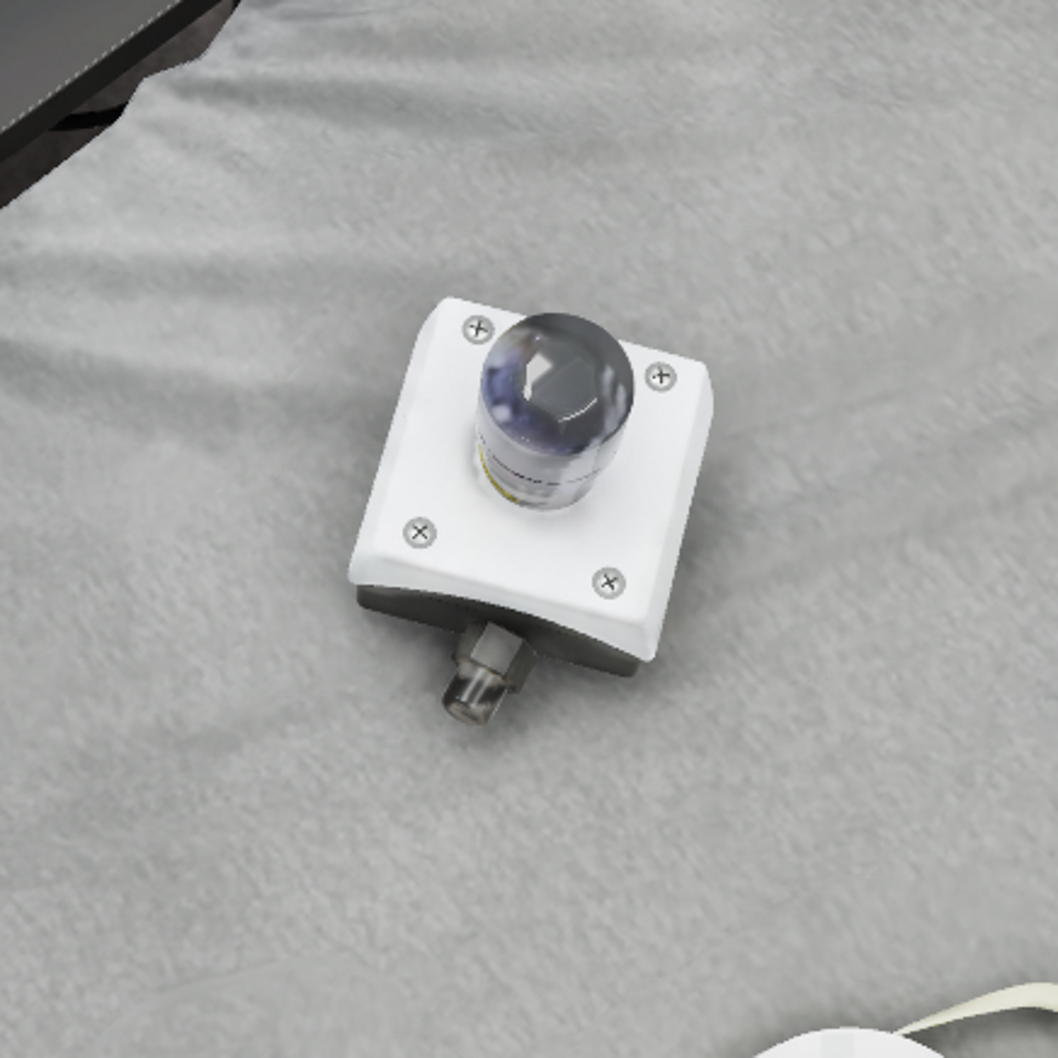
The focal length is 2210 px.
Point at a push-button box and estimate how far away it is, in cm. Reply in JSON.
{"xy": [556, 440], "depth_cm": 50.5}
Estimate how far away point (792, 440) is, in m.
0.620
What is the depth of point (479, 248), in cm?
63.7
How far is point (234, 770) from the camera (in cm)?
57.8
